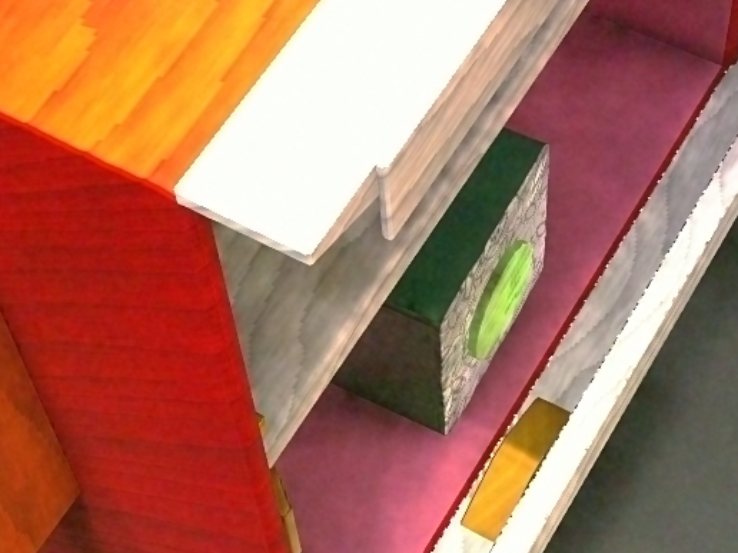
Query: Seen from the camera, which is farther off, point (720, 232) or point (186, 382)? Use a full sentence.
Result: Measured from the camera, the farther of point (720, 232) and point (186, 382) is point (720, 232).
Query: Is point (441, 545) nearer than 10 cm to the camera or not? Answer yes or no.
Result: no
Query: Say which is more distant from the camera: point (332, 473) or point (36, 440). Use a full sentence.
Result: When point (332, 473) and point (36, 440) are compared by camera distance, the farther is point (332, 473).
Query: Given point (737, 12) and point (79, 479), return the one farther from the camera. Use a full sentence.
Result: Ranking point (737, 12) and point (79, 479) by depth, the farther comes out as point (737, 12).
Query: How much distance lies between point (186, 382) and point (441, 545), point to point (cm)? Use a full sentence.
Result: The distance of point (186, 382) from point (441, 545) is about 10.7 cm.
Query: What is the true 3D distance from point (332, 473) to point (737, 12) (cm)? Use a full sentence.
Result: Taking depth into account, point (332, 473) and point (737, 12) are 10.6 cm apart.
